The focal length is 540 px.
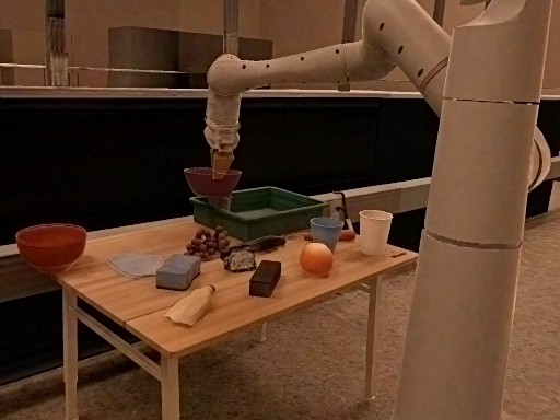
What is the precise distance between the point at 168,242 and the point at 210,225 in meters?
0.158

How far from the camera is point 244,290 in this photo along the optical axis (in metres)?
1.145

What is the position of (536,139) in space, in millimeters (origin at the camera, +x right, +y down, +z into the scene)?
(421, -116, 893)

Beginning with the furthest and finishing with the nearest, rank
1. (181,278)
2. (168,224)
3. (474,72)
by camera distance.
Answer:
(168,224), (181,278), (474,72)

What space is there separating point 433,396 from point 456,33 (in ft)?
1.871

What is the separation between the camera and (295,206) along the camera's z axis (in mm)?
1715

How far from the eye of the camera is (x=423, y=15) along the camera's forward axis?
1.052 meters

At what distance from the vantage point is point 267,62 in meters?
1.243

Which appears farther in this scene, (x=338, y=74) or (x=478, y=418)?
(x=338, y=74)

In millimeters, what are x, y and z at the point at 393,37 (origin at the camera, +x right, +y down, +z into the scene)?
(221, -337, 1064)

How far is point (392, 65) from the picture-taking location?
3.976 feet

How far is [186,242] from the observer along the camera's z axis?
1.423m

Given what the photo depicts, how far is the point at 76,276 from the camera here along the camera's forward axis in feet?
3.817

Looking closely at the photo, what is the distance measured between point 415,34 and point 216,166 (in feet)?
1.912

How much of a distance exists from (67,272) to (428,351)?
0.767 m

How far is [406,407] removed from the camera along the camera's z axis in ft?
3.049

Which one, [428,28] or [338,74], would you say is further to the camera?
[338,74]

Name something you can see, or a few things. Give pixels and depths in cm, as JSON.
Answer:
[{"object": "orange fruit", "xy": [313, 261], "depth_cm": 123.1}, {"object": "grapes", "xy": [218, 245], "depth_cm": 137.0}, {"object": "white cup", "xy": [373, 228], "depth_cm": 137.8}, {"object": "red bowl", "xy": [57, 256], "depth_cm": 112.8}, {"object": "purple bowl", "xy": [220, 188], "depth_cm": 143.8}, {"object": "blue sponge", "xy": [183, 273], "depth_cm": 110.8}]
